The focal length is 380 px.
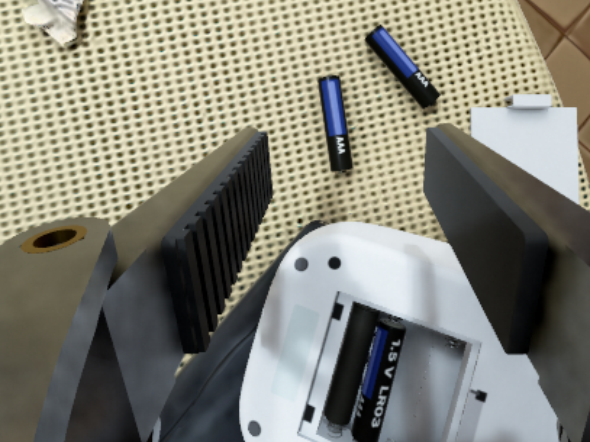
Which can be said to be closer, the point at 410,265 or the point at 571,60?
the point at 410,265

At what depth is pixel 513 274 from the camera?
52 millimetres

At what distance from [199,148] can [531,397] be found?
0.160m

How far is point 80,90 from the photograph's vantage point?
0.575 feet

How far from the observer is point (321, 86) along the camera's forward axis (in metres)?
0.164

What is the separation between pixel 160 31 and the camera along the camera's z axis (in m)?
0.171

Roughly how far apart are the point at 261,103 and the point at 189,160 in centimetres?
4.2

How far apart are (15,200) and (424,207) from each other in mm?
186

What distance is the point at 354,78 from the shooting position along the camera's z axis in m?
0.173

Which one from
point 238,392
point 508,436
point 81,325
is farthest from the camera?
point 238,392

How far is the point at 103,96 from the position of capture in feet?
0.575

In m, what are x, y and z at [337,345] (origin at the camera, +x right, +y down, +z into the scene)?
(0.017, 0.045, 0.148)

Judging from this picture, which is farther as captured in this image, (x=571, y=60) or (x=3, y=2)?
(x=571, y=60)

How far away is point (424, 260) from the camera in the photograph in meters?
0.136

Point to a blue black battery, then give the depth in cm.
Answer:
[328, 86], 16.2 cm

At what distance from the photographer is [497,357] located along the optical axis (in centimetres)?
12.7

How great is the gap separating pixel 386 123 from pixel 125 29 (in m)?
0.127

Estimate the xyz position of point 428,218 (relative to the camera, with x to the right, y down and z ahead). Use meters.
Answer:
(0.065, -0.002, 0.180)
